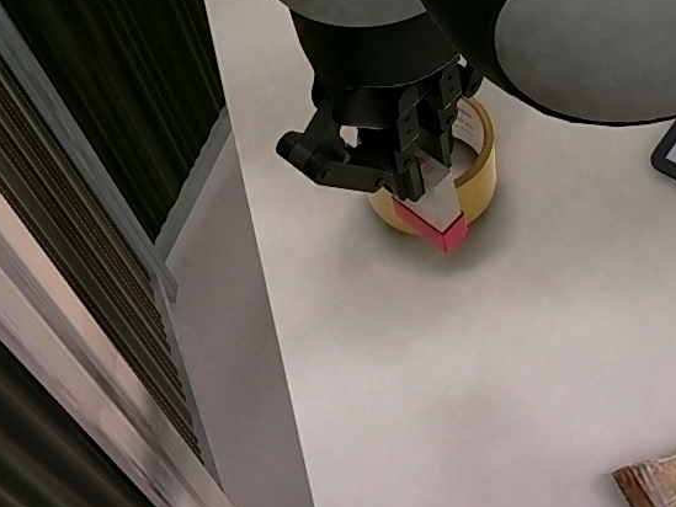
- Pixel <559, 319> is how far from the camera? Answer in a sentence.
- The distance from the camera to pixel <559, 319> is 0.684 meters.
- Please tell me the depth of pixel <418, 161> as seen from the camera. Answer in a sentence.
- The camera depth at pixel <418, 161> is 0.527 meters.
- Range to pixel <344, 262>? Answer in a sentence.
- The z-distance from the camera to pixel <344, 262> is 0.725 meters.
